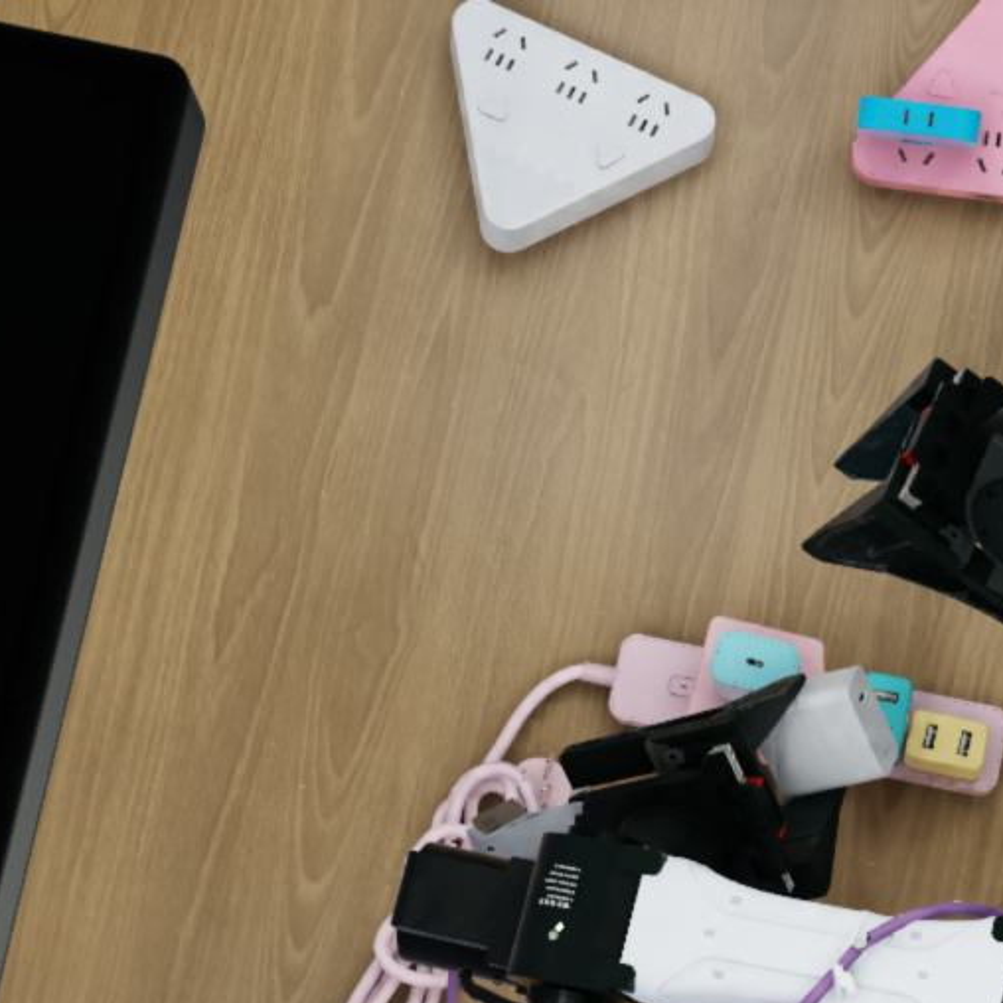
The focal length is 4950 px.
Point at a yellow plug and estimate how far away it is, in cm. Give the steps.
Position in the image: (934, 739)
Endpoints: (906, 738), (985, 755)
Apparent size = √((985 - 906)² + (755 - 738)²) = 81 px
Real size ≈ 4.1 cm
Distance from the camera = focal length × real size / apparent size = 4950 × 4.1 / 81 = 250.6 cm
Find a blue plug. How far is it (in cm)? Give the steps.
Position in the image: (905, 127)
Endpoints: (856, 115), (978, 130)
Apparent size = √((978 - 856)² + (130 - 115)²) = 123 px
Real size ≈ 6.3 cm
Distance from the camera = focal length × real size / apparent size = 4950 × 6.3 / 123 = 253.5 cm
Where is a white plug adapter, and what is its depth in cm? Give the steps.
Position in the image: (818, 753)
Endpoints: (811, 676), (839, 787)
Apparent size = √((839 - 811)² + (787 - 676)²) = 114 px
Real size ≈ 5.5 cm
Distance from the camera = focal length × real size / apparent size = 4950 × 5.5 / 114 = 238.8 cm
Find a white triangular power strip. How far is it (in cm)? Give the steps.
Position in the image: (557, 158)
Endpoints: (464, 130), (692, 92)
Apparent size = √((692 - 464)² + (130 - 92)²) = 231 px
Real size ≈ 12.2 cm
Distance from the camera = focal length × real size / apparent size = 4950 × 12.2 / 231 = 261.4 cm
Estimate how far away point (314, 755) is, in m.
2.572
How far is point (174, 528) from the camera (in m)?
2.593
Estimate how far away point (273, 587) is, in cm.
258.7
